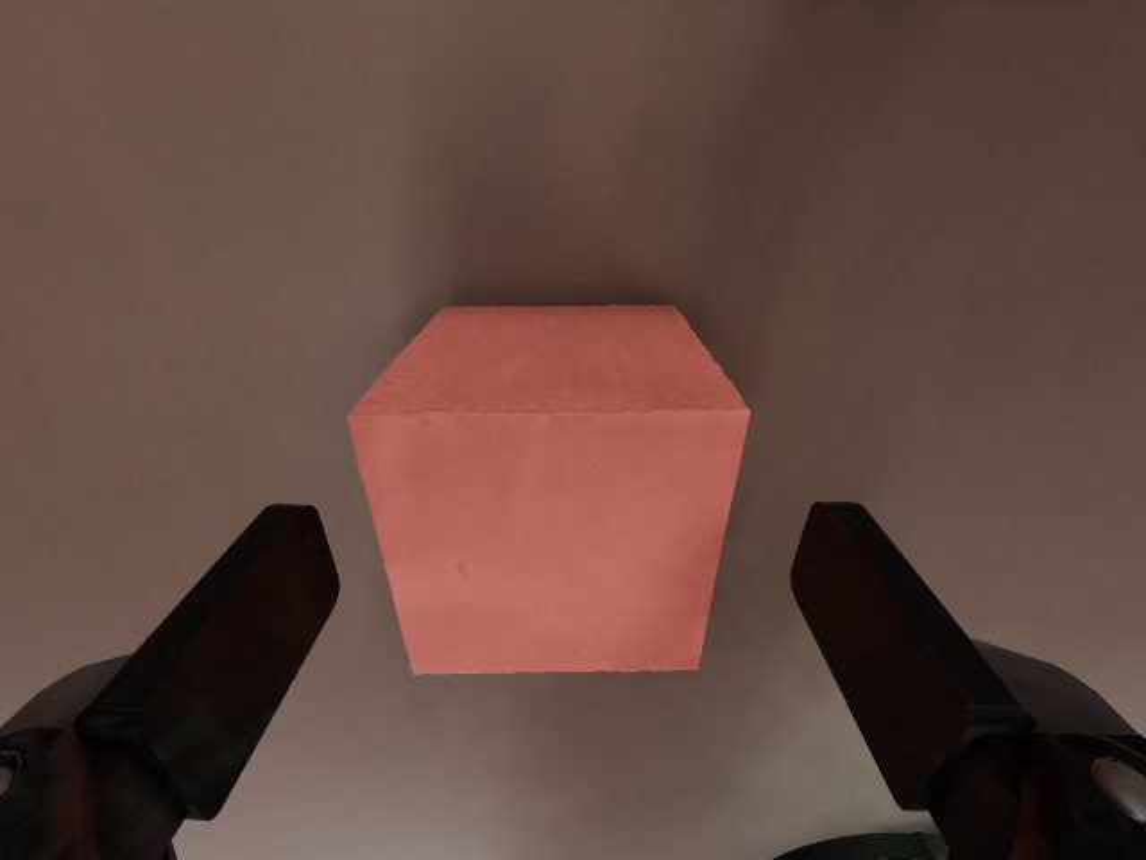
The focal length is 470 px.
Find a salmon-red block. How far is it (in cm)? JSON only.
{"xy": [536, 543], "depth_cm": 8.2}
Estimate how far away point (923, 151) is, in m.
0.105
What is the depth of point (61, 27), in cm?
9.3
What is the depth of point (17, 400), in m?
0.134
